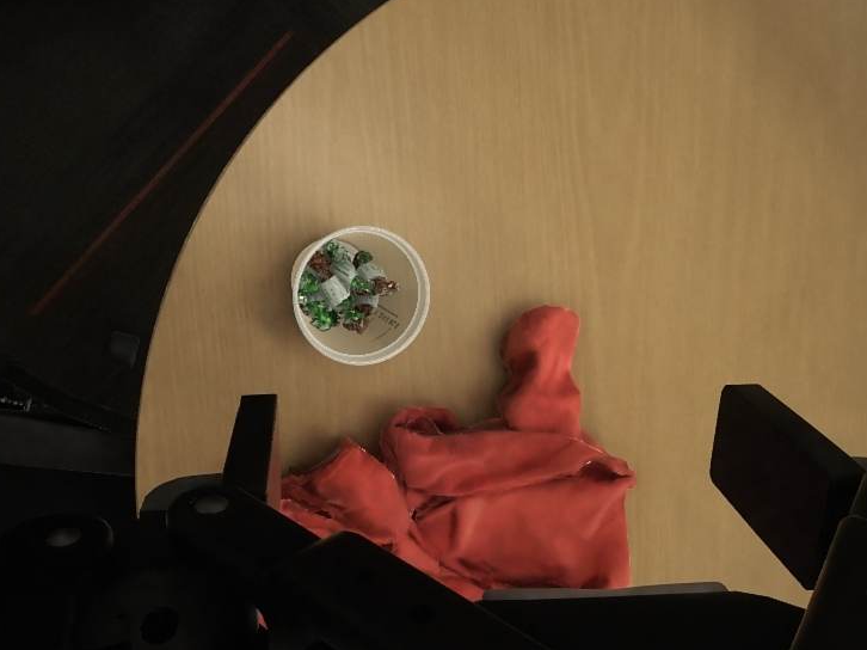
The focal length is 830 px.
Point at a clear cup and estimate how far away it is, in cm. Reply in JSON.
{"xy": [381, 337], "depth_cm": 58.8}
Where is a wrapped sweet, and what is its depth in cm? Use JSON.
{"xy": [339, 294], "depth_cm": 60.6}
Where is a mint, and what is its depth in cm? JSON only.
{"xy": [380, 284], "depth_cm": 60.0}
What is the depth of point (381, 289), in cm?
59.8
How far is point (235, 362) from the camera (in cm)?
65.1
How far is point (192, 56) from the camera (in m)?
1.287
